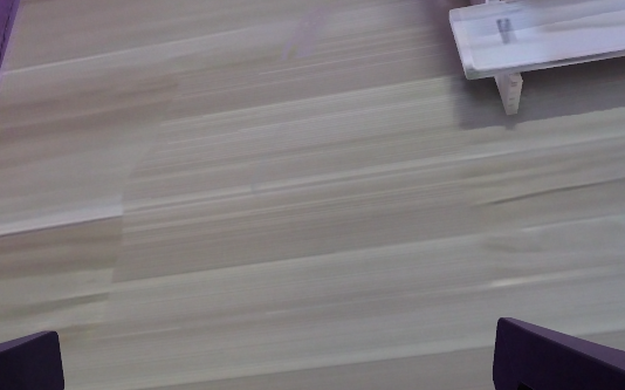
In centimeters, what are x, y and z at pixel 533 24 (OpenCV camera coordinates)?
(15.5, -12.1, 44.7)

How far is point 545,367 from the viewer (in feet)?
0.341

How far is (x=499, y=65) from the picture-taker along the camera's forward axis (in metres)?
0.431

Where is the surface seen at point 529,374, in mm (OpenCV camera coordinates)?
(37, 31, 111)

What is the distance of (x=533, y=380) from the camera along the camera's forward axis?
0.109m

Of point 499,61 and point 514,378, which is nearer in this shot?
point 514,378

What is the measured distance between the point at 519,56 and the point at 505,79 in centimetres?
2.0

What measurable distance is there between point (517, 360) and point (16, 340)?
0.091 meters

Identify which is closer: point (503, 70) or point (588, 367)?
point (588, 367)

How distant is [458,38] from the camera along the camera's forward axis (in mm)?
451

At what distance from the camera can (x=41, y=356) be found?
12.1cm

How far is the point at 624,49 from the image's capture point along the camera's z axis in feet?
1.387

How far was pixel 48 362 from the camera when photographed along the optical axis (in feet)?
0.409

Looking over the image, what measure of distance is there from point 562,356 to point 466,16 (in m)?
0.401

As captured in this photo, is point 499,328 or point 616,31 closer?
point 499,328

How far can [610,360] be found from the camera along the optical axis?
8.7 centimetres

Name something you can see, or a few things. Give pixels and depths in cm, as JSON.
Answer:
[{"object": "wooden tiered shelf", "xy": [495, 45], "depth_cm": 44.2}]

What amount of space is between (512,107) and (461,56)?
0.051 m
